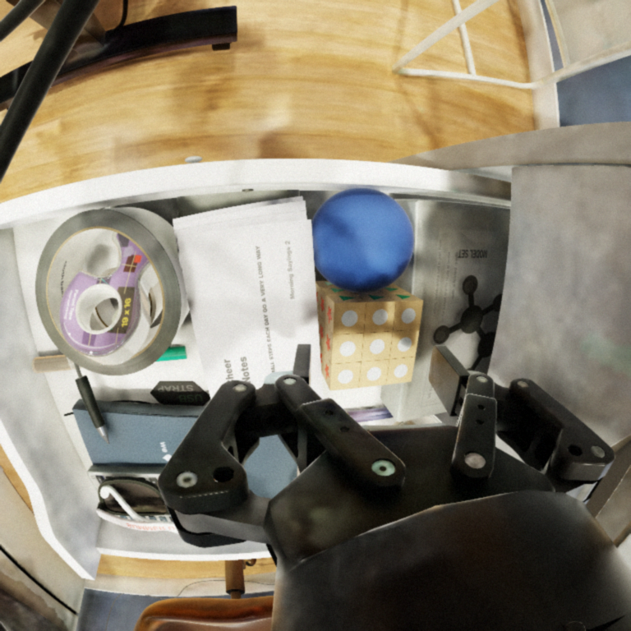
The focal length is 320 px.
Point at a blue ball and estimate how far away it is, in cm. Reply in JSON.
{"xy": [370, 221], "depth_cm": 16.0}
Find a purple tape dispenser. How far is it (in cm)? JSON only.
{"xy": [75, 332], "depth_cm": 14.1}
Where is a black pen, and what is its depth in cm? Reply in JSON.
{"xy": [95, 419], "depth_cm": 18.7}
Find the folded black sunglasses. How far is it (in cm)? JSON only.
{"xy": [126, 491], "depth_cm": 20.3}
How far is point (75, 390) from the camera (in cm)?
21.3
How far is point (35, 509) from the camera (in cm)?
15.4
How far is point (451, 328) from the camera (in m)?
0.218
